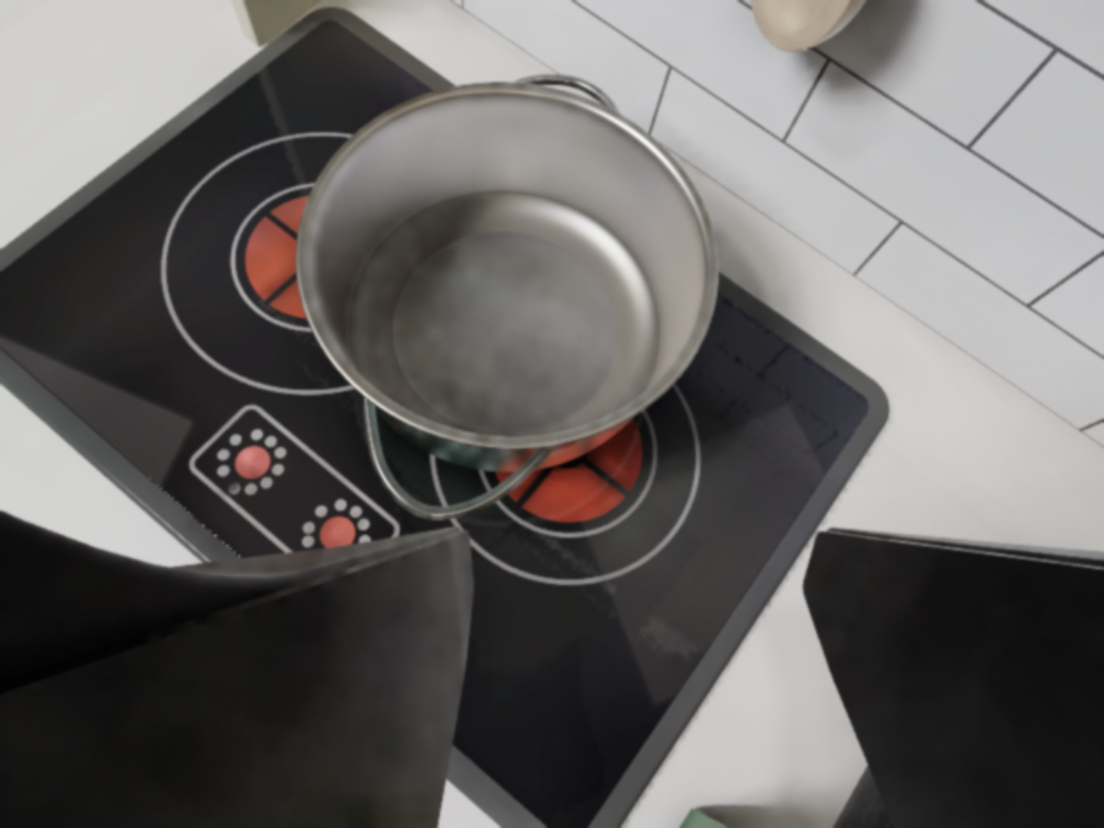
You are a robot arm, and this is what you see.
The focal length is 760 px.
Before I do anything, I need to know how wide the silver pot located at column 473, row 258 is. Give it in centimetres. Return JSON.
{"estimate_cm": 12.0}
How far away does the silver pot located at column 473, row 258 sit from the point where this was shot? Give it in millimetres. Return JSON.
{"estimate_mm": 276}
